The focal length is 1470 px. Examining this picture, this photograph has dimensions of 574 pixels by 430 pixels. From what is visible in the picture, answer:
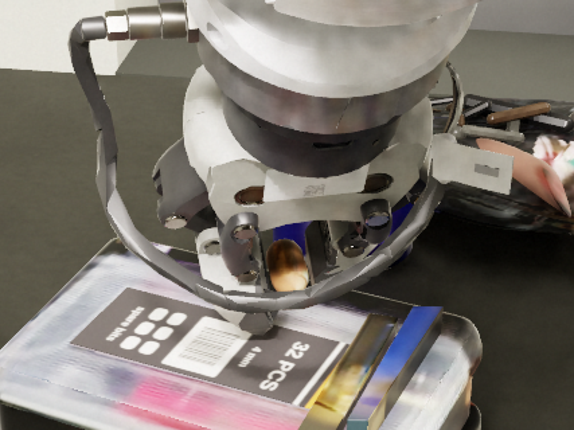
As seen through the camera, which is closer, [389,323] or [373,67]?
[373,67]

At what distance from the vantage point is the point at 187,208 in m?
0.48

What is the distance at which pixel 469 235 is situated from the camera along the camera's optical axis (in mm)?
728

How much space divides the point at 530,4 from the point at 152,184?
1669mm

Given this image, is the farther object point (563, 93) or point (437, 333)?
point (563, 93)

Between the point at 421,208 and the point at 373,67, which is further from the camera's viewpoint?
the point at 421,208

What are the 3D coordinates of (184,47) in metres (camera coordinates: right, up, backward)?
(-0.160, 0.262, -2.302)

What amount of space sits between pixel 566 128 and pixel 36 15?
5.051 ft

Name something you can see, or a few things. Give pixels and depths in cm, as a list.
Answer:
- small brown capsule [280, 264]: 55.8 cm
- pink pointed wedge [534, 179]: 72.3 cm

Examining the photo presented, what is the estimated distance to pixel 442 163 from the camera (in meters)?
0.41

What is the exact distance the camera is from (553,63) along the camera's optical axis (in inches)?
88.64

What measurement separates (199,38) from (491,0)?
200.1 centimetres

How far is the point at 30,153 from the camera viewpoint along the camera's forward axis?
0.81m

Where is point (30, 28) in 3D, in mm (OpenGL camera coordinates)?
(-387, 281, -2217)

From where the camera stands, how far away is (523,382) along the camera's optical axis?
0.61 meters

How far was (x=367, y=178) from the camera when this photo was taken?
47.0 centimetres

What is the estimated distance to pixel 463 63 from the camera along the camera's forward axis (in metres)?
2.25

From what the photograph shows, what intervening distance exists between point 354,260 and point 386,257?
0.394 feet
